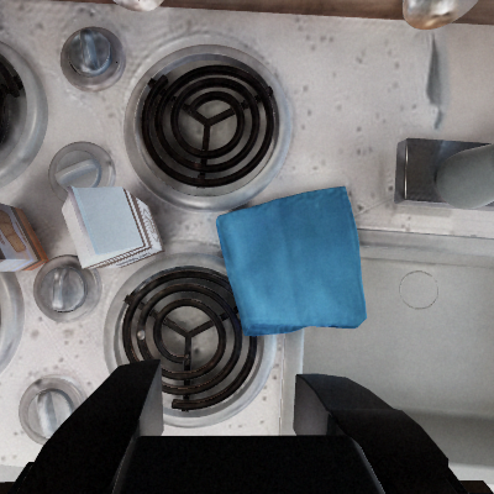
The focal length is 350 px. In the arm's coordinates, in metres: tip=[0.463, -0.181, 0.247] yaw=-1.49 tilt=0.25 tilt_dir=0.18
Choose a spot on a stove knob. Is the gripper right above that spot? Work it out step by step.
Stove knob: at (93, 63)
Going straight down, the gripper lands at: (228, 318)
Gap right in the picture ~ -0.106 m
Gap up in the picture ~ 0.200 m
Picture right, in the arm's axes = (cos(yaw), sin(yaw)) = (cos(-1.49), sin(-1.49)) = (0.081, -0.997)
Picture up, in the arm's axes = (-sin(yaw), cos(yaw)) = (0.997, 0.081)
Move = gap right * picture right + gap up * picture up = -0.106 * (0.081, -0.997) + 0.200 * (0.997, 0.081) = (0.191, 0.122) m
Target = tip + move = (0.463, -0.181) + (0.191, 0.122) = (0.654, -0.059) m
Distance to move = sqrt(0.191**2 + 0.122**2) = 0.227 m
Lined up (within 0.02 m)? 0.227 >= 0.02, so no
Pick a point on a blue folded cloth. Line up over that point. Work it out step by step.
Blue folded cloth: at (289, 287)
Going straight down, the gripper lands at: (228, 318)
Gap right in the picture ~ 0.045 m
Gap up in the picture ~ 0.025 m
Picture right, in the arm's axes = (cos(yaw), sin(yaw)) = (cos(-1.49), sin(-1.49)) = (0.081, -0.997)
Picture up, in the arm's axes = (-sin(yaw), cos(yaw)) = (0.997, 0.081)
Move = gap right * picture right + gap up * picture up = 0.045 * (0.081, -0.997) + 0.025 * (0.997, 0.081) = (0.029, -0.043) m
Target = tip + move = (0.463, -0.181) + (0.029, -0.043) = (0.492, -0.224) m
Distance to move = sqrt(0.029**2 + (-0.043)**2) = 0.052 m
Lined up before the move (within 0.02 m)? 0.052 >= 0.02, so no
